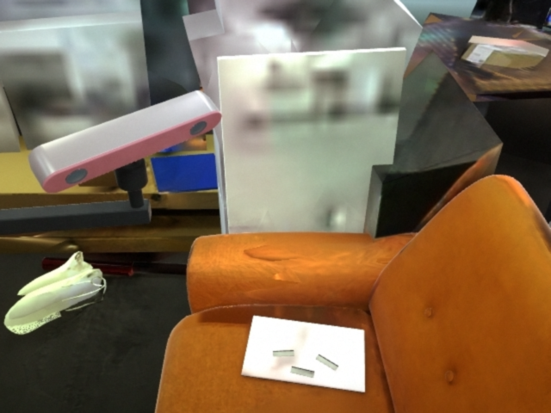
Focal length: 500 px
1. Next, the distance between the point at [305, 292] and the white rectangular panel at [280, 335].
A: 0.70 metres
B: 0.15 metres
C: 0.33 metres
B
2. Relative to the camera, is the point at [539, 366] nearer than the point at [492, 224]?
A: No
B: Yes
B
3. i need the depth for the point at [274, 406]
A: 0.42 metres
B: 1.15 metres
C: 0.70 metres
B
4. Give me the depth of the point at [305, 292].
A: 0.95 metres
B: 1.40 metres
B
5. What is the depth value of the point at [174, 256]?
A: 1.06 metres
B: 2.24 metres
B
